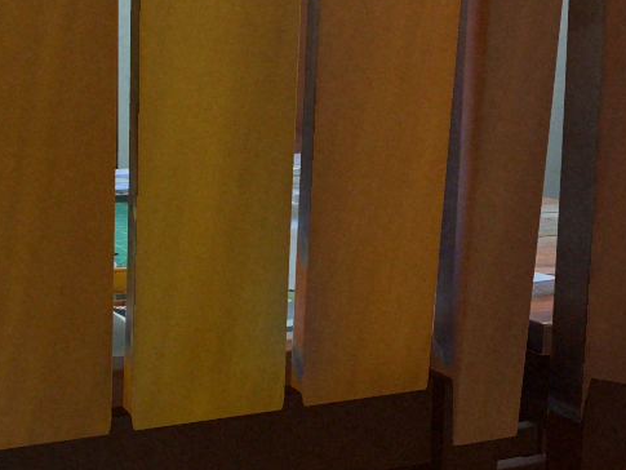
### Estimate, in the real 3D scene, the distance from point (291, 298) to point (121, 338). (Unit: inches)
6.7in

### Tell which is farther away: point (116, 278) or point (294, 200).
point (294, 200)

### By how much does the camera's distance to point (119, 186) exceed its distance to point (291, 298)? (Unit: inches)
20.3in

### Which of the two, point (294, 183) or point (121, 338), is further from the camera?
point (294, 183)

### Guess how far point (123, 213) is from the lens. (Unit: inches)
43.5in

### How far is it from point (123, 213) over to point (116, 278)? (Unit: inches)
18.4in

